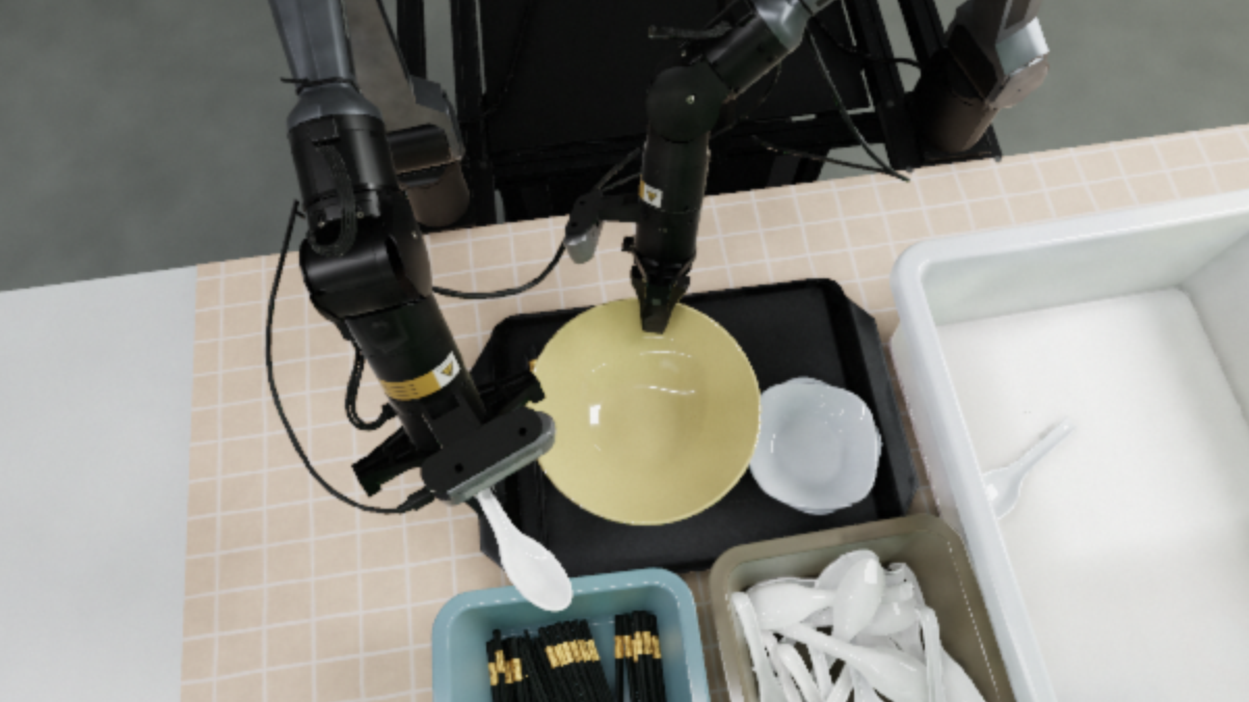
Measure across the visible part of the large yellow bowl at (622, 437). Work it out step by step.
Real span ≈ 21.9 cm
Edge pixels: (621, 299), (670, 523)
Span in pixels = sqrt((670 - 621)^2 + (523 - 299)^2) = 229 px
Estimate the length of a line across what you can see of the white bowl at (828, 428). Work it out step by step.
Real span ≈ 12.4 cm
Edge pixels: (813, 384), (813, 508)
Span in pixels = 508 - 384 = 124 px
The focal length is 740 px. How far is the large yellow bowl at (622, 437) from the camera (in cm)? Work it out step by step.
Depth = focal length * real span / span in pixels = 740 * 21.9 / 229 = 70.8 cm
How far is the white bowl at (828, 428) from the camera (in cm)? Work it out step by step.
Depth = focal length * real span / span in pixels = 740 * 12.4 / 124 = 74.0 cm
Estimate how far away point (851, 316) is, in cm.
78.6
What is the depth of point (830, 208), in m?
0.853
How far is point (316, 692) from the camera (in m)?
0.703
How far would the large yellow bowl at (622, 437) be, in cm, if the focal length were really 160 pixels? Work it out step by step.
Depth = focal length * real span / span in pixels = 160 * 21.9 / 229 = 15.3 cm
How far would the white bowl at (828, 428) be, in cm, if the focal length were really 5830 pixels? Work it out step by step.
Depth = focal length * real span / span in pixels = 5830 * 12.4 / 124 = 583.0 cm
